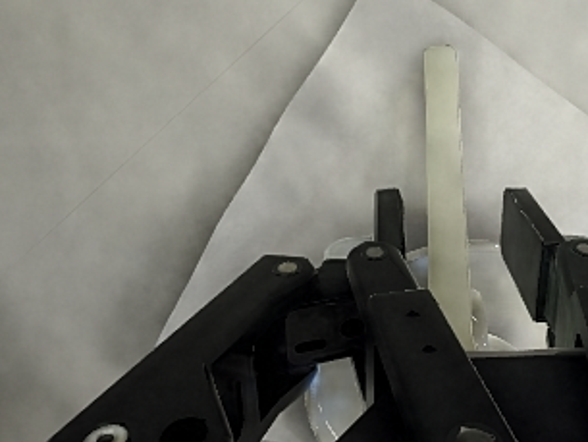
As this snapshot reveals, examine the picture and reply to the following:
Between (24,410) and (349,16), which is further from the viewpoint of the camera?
(24,410)

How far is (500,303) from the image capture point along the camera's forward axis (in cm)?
21.0

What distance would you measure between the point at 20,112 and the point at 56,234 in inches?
1.81

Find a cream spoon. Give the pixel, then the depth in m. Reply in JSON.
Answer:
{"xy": [452, 217], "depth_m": 0.167}

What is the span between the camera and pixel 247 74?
0.194 metres

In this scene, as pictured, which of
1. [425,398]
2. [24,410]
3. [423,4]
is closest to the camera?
[425,398]

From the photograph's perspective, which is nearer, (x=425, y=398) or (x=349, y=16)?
(x=425, y=398)

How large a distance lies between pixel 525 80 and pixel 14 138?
0.584 feet

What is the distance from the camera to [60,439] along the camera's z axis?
0.279 ft

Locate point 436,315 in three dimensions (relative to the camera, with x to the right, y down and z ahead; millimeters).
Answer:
(24, 15, 94)

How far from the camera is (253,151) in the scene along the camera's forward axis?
20.5 cm

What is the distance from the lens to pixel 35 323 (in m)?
0.245

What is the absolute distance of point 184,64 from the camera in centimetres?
19.5

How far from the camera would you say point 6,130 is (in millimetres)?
213

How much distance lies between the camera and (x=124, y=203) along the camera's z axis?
219 mm

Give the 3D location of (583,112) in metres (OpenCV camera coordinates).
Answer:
(0.103, -0.038, 0.183)

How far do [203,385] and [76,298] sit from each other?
0.531 ft

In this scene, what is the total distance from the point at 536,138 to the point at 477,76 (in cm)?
3.2
